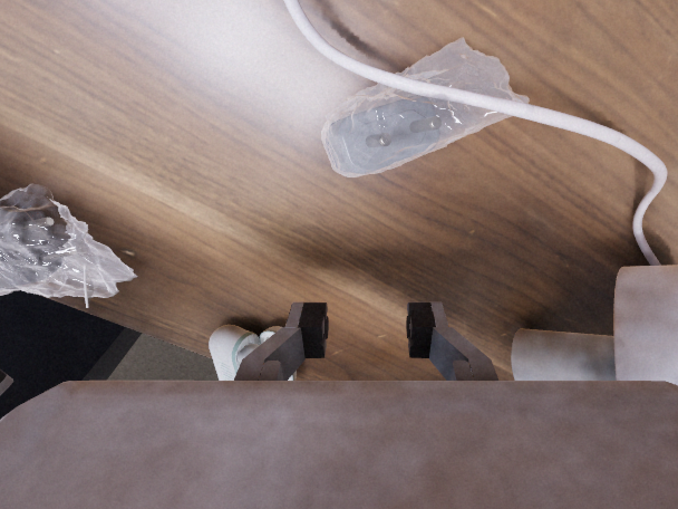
does the spot at (597, 169) sit closer to the lens than the spot at (155, 374) does
Reply YES or NO.
YES
What is the direct line distance between the spot at (155, 374) and the spot at (170, 97)? Measure in inches. Just the number.
70.6
Of the spot at (170, 97) and the spot at (109, 315), which is a longer way from the camera?
spot at (109, 315)
Find the distance between the spot at (504, 42) and the camera. Measure in inches. Just the number.
5.5
